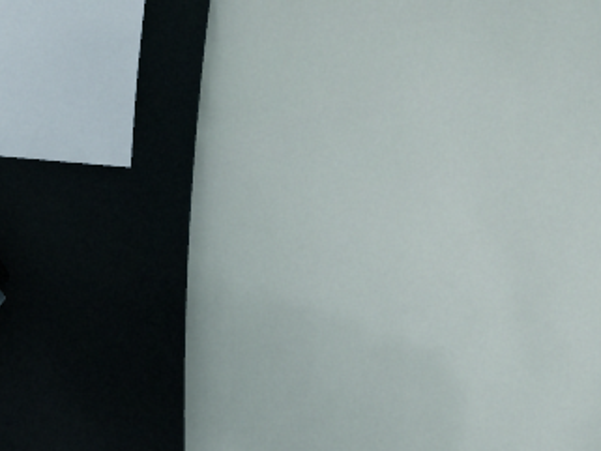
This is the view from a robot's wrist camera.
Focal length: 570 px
- sensor-to-spot at pixel (113, 294) distance (inches): 4.5
- the spot at pixel (75, 420) distance to camera (inches): 4.5
- measured depth of the spot at pixel (120, 262) (inches): 4.4
- range to the spot at pixel (178, 349) (inches): 4.7
- depth to the spot at pixel (47, 66) (inches): 4.0
- the spot at pixel (68, 139) camera range (inches): 4.2
- camera range to the spot at pixel (109, 347) (inches): 4.5
